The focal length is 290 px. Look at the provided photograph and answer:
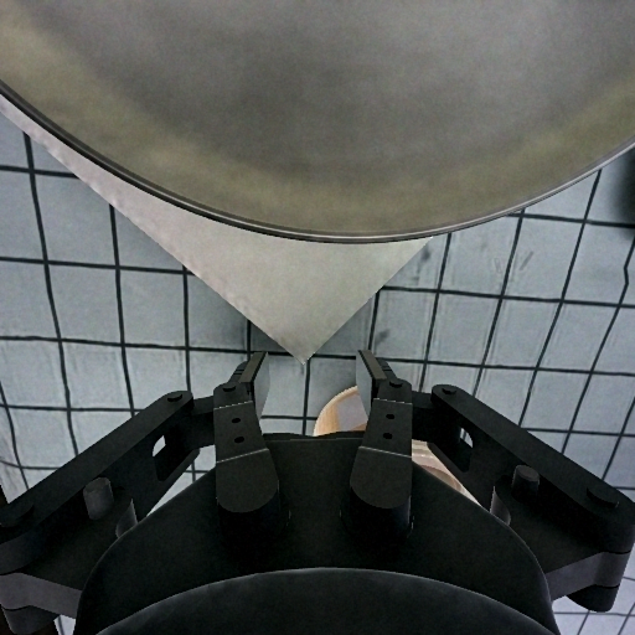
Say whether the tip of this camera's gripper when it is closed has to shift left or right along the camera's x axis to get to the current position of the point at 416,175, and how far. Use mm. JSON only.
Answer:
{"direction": "right", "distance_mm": 20}

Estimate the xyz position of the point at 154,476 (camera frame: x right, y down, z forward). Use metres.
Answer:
(-0.050, 0.049, 0.088)

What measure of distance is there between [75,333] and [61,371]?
0.028 meters

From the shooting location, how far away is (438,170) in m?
0.050

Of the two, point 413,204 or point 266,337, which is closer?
point 413,204

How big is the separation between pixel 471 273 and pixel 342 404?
0.110m

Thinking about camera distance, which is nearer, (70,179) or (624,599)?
(70,179)

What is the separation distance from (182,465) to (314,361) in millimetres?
97

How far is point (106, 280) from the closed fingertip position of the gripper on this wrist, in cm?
13.1

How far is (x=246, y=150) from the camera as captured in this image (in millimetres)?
49

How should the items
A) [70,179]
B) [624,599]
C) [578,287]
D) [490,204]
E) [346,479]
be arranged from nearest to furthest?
1. [490,204]
2. [346,479]
3. [70,179]
4. [578,287]
5. [624,599]

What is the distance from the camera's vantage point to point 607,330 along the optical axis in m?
0.182

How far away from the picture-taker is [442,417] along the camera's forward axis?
103 millimetres

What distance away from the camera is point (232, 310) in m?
0.172

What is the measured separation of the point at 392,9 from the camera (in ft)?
0.155

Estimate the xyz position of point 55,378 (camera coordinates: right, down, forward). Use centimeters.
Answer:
(-16.5, 3.9, 17.9)

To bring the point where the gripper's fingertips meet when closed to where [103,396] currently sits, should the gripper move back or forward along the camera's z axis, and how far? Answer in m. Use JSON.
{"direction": "forward", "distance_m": 0.031}

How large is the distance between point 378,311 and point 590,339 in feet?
0.459

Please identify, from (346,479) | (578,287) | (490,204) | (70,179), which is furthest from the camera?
(578,287)

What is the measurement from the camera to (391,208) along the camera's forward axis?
48 mm

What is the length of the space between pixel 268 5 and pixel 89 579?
0.335 feet

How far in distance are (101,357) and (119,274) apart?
0.179 feet

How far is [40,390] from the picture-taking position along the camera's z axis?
7.09 inches

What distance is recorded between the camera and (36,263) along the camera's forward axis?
6.34 inches

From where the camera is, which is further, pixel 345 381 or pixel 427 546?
pixel 345 381

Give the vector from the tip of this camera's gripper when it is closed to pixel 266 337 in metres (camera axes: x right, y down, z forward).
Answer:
(-0.029, -0.016, 0.023)

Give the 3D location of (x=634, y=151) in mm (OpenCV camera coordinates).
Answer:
(175, -91, 158)
